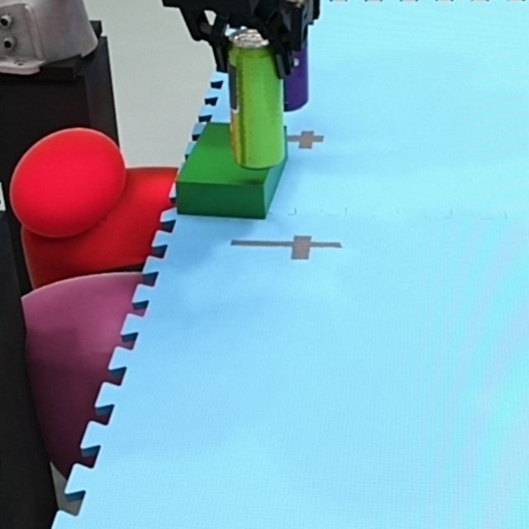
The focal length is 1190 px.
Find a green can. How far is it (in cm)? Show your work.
Position in the image: (250, 145)
Edge pixels: (229, 100), (282, 97)
Span in the image = sqrt((282 - 229)^2 + (100 - 97)^2) = 53 px
Actual span ≈ 5.7 cm
Distance from the camera = focal length * actual span / span in the image = 1190 * 5.7 / 53 = 128.0 cm
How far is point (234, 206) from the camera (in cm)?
136.7
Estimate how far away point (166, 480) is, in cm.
100.6
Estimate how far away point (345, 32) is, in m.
1.853
